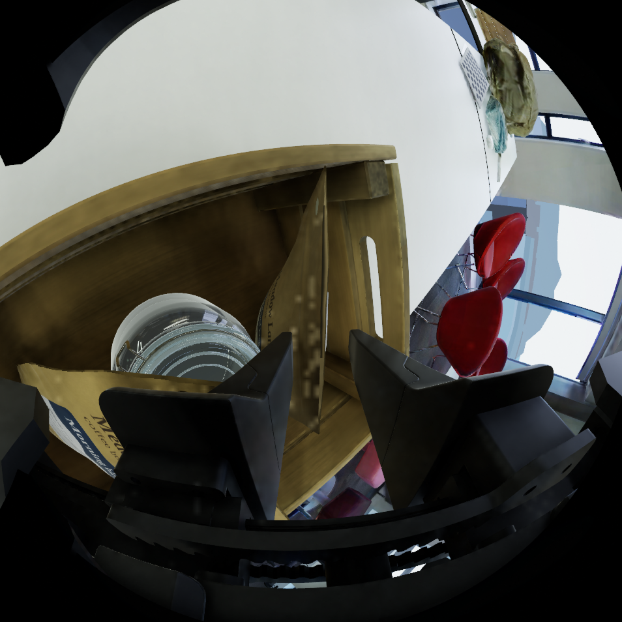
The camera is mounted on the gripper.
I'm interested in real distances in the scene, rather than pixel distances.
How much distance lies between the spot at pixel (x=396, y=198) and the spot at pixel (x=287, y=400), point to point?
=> 13.5 cm.
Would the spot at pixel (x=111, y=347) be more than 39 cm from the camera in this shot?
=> Nope.
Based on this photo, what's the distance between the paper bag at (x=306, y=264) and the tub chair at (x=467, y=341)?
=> 178.3 cm.
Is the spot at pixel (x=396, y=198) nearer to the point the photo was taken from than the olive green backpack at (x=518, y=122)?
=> Yep.
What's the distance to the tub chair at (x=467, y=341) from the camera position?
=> 155.1 cm.
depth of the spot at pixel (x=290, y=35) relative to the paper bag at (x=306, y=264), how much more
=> 5.9 cm.
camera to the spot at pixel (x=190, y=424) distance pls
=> 3.8 cm.
